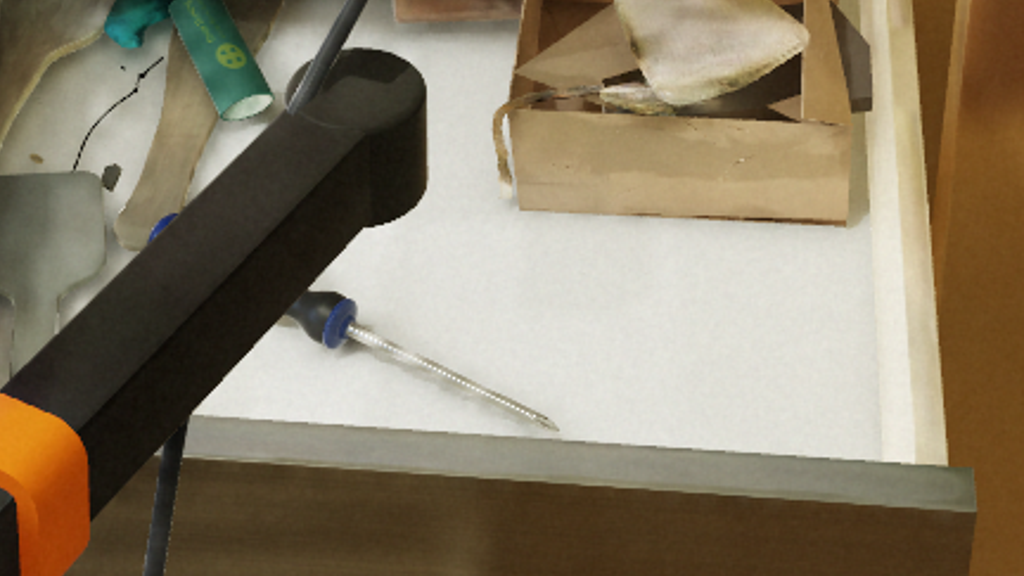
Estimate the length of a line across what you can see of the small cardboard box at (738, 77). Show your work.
Actual size ≈ 16.0 cm
Edges: (512, 66), (872, 84)
Size in the image = √((872 - 512)² + (84 - 66)²) = 360 px
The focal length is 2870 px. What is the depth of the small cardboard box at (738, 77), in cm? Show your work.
Distance = focal length · actual size / size in the image = 2870 · 16.0 / 360 = 127.6 cm
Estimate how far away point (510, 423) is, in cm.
114.6
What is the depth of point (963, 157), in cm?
130.4
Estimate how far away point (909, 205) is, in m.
1.109
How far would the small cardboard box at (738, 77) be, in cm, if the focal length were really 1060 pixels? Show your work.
Distance = focal length · actual size / size in the image = 1060 · 16.0 / 360 = 47.1 cm
